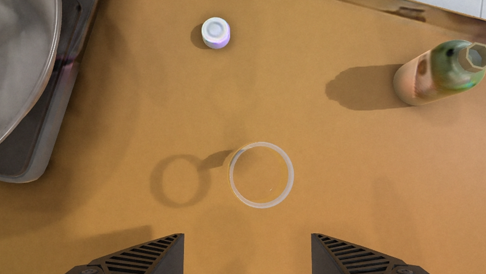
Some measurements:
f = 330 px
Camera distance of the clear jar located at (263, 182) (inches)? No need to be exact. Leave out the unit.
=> 10
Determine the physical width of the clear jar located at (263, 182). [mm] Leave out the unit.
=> 42
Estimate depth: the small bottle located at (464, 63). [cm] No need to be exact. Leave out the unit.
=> 21
